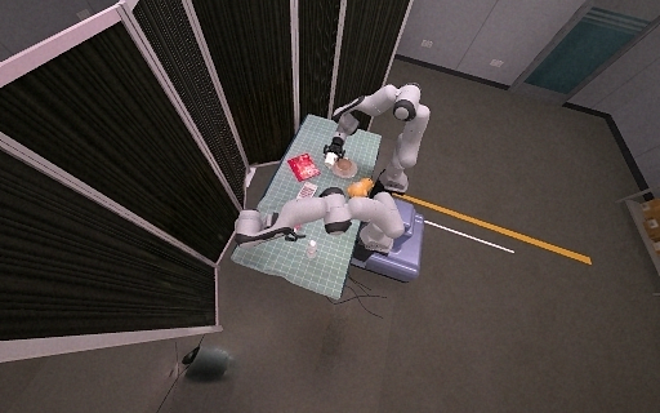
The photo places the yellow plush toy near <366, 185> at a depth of 1.52 m.
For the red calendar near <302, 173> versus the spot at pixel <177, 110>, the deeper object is the red calendar near <302, 173>.
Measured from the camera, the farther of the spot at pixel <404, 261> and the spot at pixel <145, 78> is the spot at pixel <404, 261>.
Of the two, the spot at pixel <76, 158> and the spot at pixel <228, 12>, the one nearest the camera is the spot at pixel <76, 158>.
